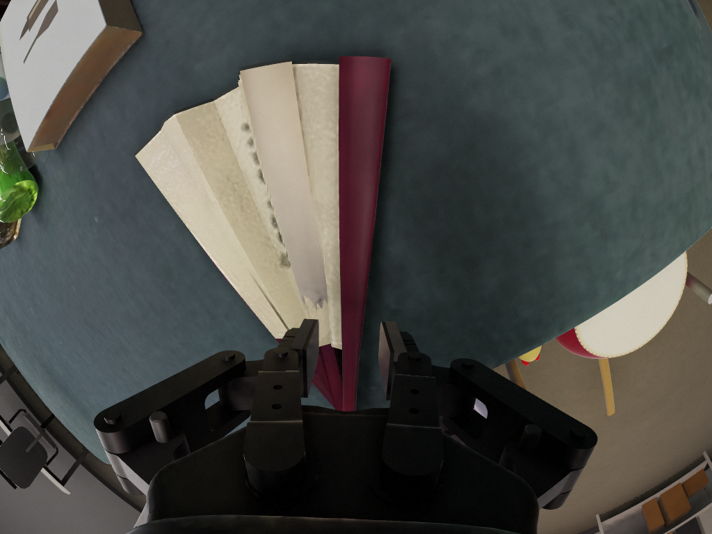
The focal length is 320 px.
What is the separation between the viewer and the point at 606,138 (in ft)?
0.53

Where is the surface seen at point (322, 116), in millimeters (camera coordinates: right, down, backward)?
(-20, -90, -177)

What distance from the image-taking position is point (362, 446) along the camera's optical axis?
0.219 ft

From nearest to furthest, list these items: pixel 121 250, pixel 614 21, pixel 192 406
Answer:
pixel 192 406 < pixel 614 21 < pixel 121 250

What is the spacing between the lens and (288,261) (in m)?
0.23

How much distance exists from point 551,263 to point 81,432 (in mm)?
1014

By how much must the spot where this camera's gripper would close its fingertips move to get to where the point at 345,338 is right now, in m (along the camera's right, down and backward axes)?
(-0.003, 0.012, -0.067)

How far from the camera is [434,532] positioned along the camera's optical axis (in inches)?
0.88

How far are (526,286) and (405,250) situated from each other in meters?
0.10

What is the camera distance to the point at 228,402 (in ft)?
0.33

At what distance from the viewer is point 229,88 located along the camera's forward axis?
0.19 meters

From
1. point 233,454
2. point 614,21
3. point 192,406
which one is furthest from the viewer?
point 614,21

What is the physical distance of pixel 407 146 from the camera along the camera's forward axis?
18.8cm

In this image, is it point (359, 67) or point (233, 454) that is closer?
point (233, 454)

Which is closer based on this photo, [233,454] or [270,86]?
[233,454]

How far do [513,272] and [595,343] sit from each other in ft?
1.27

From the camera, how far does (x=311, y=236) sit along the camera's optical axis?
0.647 ft

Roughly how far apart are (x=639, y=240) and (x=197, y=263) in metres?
0.36

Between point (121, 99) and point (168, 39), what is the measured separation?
0.07 meters

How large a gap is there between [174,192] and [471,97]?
0.707ft

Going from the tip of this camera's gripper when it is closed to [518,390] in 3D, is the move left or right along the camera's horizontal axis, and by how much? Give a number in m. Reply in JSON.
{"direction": "right", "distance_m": 0.054}

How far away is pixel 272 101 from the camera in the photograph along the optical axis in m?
0.16

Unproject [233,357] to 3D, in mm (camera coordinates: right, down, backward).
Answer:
(-42, 31, -103)

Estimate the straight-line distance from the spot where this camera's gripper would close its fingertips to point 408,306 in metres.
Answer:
0.10

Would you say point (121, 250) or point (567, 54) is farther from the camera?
point (121, 250)

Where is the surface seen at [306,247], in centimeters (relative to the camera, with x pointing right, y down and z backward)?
(-3.1, -1.2, -19.8)

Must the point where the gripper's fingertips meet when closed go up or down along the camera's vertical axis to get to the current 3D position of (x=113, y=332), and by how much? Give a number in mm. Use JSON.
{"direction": "down", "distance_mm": 43}
